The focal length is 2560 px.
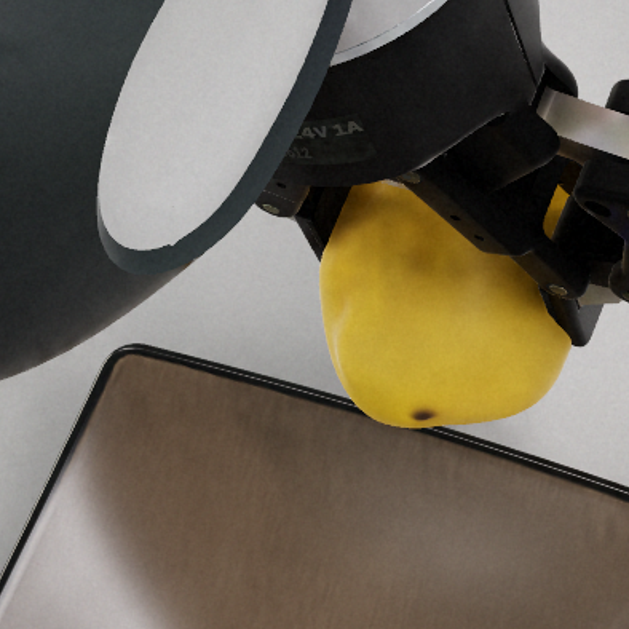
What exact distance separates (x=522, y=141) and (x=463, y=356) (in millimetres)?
88

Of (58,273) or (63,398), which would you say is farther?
(63,398)

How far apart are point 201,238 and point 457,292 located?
241 millimetres

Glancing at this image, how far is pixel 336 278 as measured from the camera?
23.73 inches

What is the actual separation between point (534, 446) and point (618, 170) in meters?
0.219

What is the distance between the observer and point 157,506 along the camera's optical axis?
2.254 ft

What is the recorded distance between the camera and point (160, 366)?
2.260 feet

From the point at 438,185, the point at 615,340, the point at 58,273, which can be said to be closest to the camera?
the point at 58,273

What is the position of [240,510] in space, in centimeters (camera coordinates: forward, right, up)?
(68.5, -2.0, -5.2)

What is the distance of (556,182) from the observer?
55.6 cm

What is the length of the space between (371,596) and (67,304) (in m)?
0.355

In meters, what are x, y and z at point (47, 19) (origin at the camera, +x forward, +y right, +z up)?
(0.306, -0.032, 0.035)

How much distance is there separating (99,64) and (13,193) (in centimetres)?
1.9

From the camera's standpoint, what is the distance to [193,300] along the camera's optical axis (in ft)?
2.522

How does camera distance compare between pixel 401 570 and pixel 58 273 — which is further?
pixel 401 570

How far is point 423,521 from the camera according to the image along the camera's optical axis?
670 mm

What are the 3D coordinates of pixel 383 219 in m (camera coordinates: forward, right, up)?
(0.597, 0.016, 0.022)

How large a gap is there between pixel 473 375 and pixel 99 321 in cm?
25.3

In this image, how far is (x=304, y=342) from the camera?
754 millimetres

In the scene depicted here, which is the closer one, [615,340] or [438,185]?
[438,185]

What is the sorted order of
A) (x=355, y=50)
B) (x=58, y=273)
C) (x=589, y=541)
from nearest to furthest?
(x=58, y=273), (x=355, y=50), (x=589, y=541)

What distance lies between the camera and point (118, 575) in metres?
0.684

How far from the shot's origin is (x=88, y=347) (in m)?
0.771
